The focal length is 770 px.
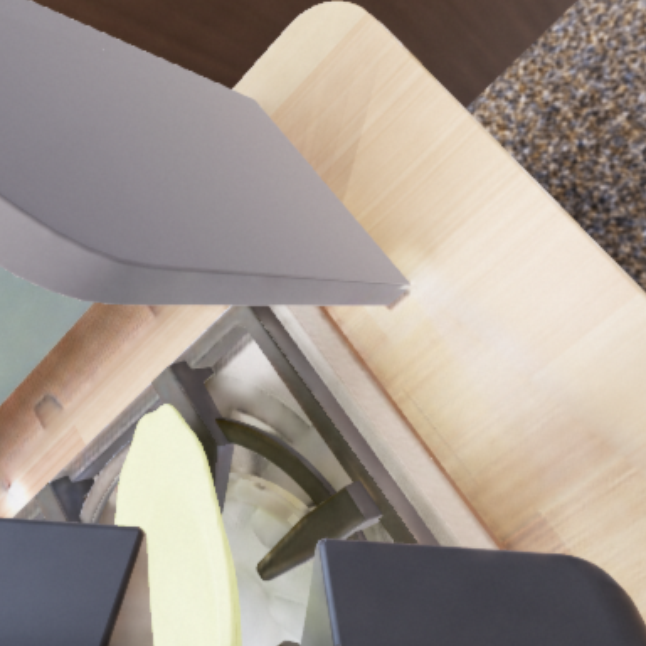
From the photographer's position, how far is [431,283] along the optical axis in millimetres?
231

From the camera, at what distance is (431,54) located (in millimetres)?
617

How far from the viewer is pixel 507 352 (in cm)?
22.2

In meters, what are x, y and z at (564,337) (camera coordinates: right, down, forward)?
(0.064, 0.003, 0.215)

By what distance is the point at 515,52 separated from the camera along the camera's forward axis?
0.72 metres

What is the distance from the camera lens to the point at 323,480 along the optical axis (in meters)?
0.22

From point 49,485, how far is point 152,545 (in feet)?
0.23

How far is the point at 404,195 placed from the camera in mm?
233

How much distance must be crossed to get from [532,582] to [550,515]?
17.8 cm

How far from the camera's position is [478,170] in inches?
8.79

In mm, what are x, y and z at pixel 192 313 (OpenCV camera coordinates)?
(-46, -4, 268)

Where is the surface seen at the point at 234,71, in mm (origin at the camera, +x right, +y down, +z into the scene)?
(-56, -160, 470)

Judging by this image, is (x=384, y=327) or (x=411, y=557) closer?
(x=411, y=557)

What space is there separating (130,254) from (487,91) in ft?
2.27

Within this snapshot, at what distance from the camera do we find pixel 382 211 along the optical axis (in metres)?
0.24

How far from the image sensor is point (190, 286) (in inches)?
5.46

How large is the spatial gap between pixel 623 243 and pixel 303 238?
584 millimetres

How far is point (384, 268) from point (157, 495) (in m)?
0.09

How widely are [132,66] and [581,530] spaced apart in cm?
16.8
